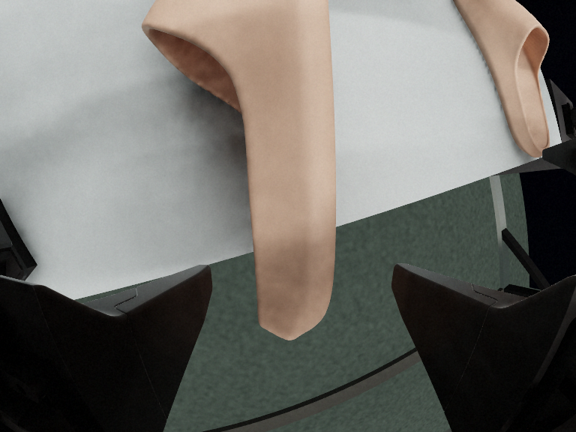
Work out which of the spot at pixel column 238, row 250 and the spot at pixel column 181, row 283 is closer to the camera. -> The spot at pixel column 181, row 283.
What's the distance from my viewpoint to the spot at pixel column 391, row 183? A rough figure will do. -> Approx. 0.20 m.
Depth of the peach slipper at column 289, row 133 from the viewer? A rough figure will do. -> Approx. 0.08 m.
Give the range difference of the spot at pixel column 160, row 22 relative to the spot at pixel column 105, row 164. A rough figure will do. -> Approx. -0.06 m.
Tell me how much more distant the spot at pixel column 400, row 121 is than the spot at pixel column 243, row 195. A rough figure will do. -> Approx. 0.03 m.
